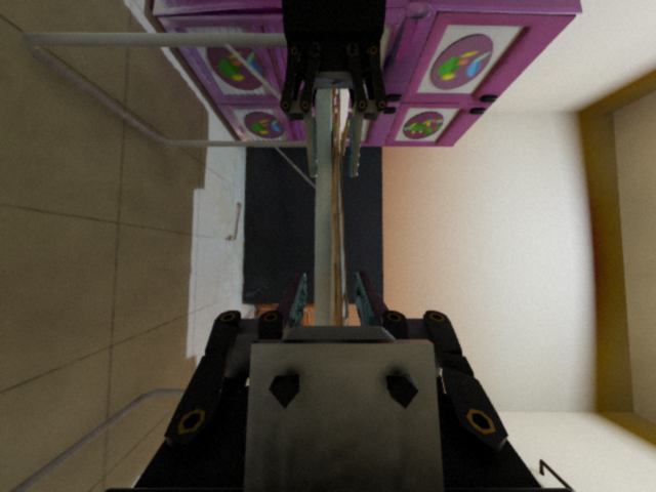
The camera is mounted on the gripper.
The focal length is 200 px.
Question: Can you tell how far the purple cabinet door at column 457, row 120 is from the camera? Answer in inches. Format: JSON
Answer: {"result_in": 50.5}

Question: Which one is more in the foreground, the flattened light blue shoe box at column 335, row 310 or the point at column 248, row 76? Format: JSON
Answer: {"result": "flattened light blue shoe box at column 335, row 310"}

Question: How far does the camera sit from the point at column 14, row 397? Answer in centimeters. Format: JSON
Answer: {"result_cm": 44.8}

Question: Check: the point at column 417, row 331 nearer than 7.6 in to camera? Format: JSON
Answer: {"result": true}

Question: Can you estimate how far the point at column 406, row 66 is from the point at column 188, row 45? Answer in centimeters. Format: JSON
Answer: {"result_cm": 93.9}

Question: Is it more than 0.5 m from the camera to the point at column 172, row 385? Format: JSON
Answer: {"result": true}

